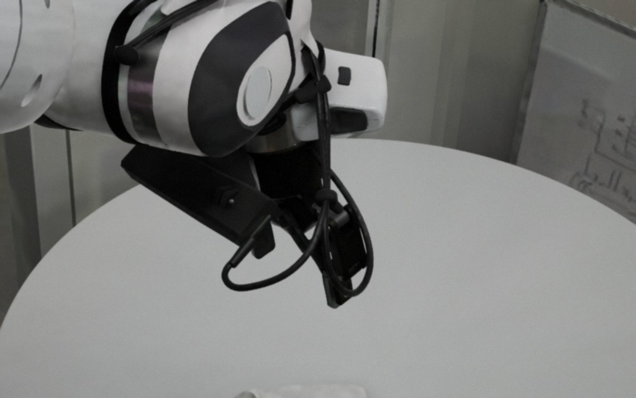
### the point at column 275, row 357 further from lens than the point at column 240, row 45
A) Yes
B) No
A

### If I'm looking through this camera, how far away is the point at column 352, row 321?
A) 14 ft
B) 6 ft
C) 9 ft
B

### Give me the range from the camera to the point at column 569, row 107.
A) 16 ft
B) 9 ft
B

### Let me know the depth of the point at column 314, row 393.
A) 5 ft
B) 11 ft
A

